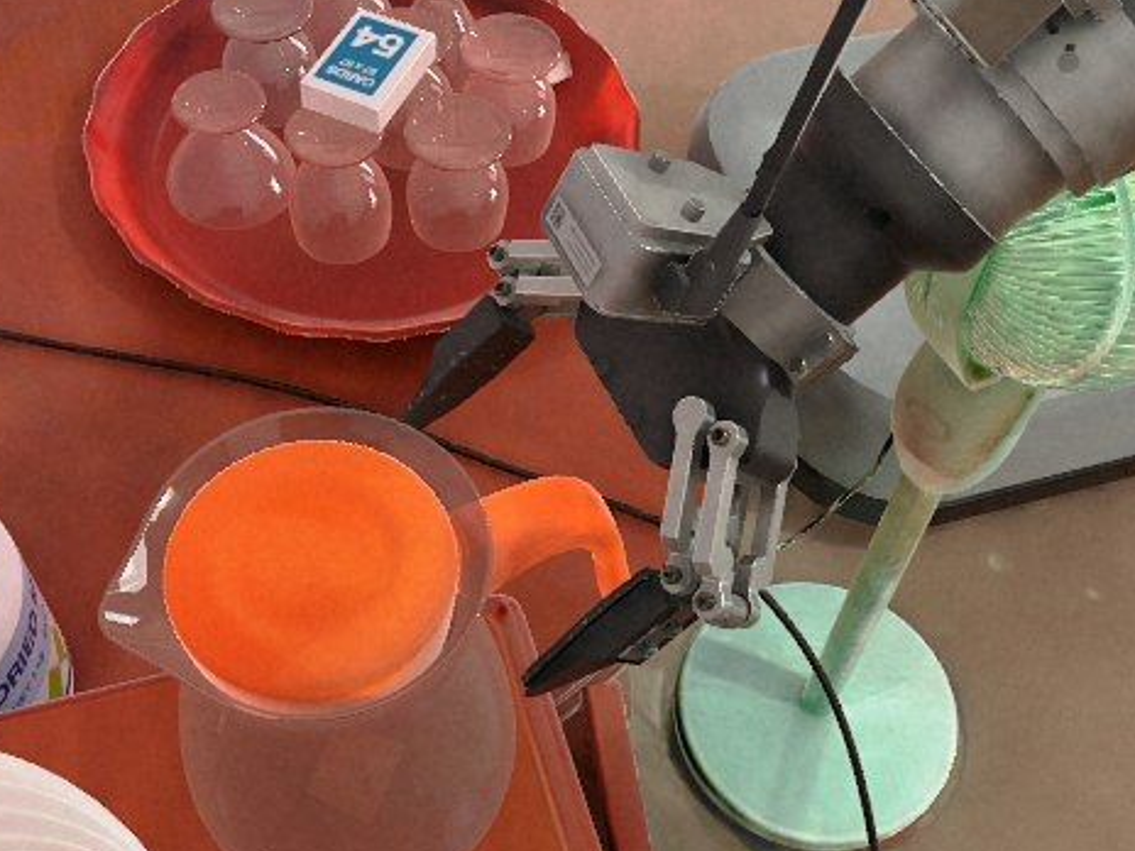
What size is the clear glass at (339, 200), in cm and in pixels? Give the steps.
Real span ~ 9.2 cm
Endpoints: (334, 117), (344, 263)
Span in pixels = sqrt((344 - 334)**2 + (263 - 117)**2) = 146 px
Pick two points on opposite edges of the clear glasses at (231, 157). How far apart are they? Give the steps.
Real span ~ 10.0 cm
Endpoints: (227, 229), (237, 70)
Span in pixels = sqrt((237 - 227)**2 + (229 - 70)**2) = 159 px
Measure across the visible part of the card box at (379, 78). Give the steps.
Real span ~ 5.6 cm
Endpoints: (333, 43), (405, 97)
Span in pixels = sqrt((405 - 333)**2 + (97 - 43)**2) = 90 px
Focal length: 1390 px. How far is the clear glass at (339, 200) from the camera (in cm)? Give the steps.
Depth = focal length * real span / span in pixels = 1390 * 9.2 / 146 = 87.6 cm
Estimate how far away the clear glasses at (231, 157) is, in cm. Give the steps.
Depth = focal length * real span / span in pixels = 1390 * 10.0 / 159 = 87.4 cm
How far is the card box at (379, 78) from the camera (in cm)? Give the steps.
Depth = focal length * real span / span in pixels = 1390 * 5.6 / 90 = 86.5 cm
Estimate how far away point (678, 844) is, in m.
1.410
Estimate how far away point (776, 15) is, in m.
2.102
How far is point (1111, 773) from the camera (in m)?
1.452
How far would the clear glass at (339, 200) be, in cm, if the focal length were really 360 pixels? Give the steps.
Depth = focal length * real span / span in pixels = 360 * 9.2 / 146 = 22.7 cm
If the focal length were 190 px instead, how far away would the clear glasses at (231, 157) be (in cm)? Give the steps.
Depth = focal length * real span / span in pixels = 190 * 10.0 / 159 = 11.9 cm
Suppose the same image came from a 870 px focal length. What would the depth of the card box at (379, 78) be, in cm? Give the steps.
Depth = focal length * real span / span in pixels = 870 * 5.6 / 90 = 54.1 cm
